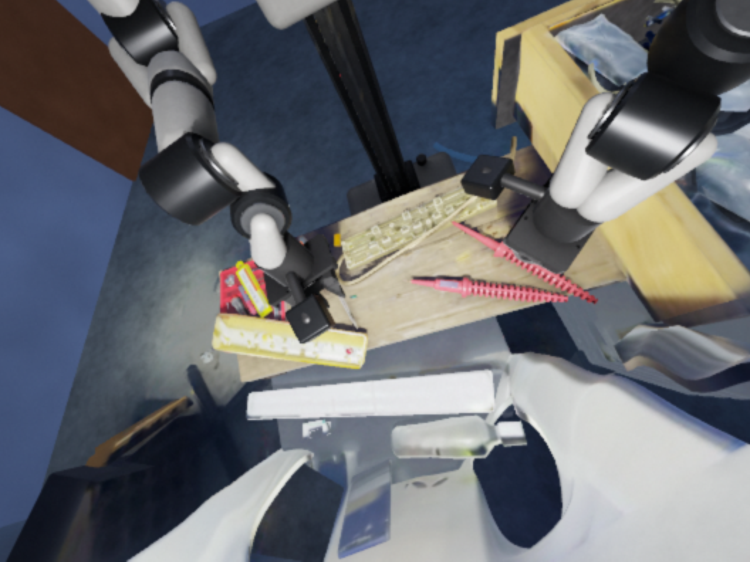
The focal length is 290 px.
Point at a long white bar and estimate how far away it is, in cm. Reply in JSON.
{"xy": [323, 399], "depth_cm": 50.4}
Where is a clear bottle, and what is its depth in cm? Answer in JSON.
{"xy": [480, 436], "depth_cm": 40.2}
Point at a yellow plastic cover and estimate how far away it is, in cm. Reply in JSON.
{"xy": [267, 332], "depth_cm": 52.6}
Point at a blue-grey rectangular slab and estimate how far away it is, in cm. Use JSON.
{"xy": [371, 486], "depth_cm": 43.1}
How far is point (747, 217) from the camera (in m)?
0.296
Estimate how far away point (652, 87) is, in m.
0.185
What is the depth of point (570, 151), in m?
0.232
